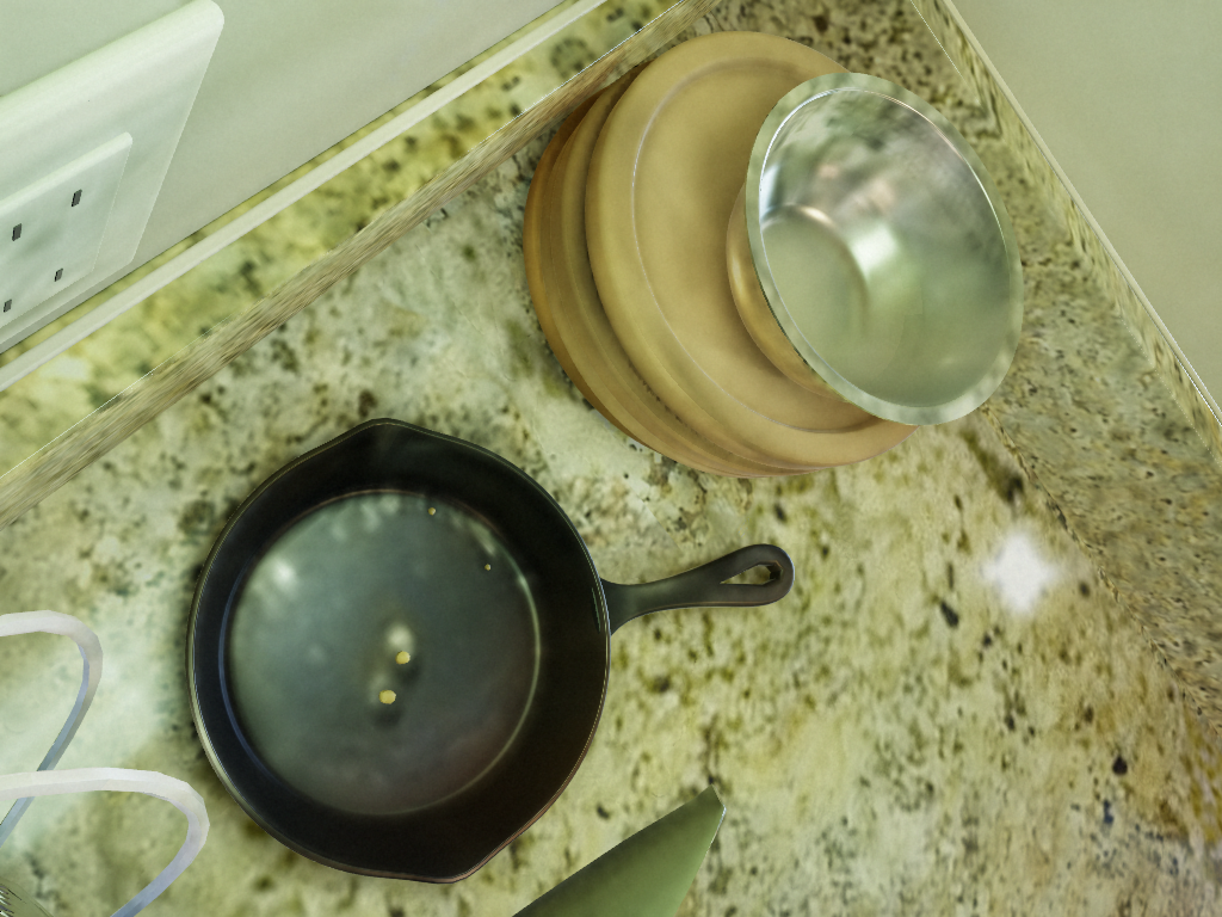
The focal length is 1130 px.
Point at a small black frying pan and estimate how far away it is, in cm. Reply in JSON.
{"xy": [481, 638], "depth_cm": 44.6}
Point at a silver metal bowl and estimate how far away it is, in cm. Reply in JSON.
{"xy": [911, 271], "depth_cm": 48.4}
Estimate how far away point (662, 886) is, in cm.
15.2
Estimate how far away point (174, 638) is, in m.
0.395
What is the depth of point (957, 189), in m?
0.464
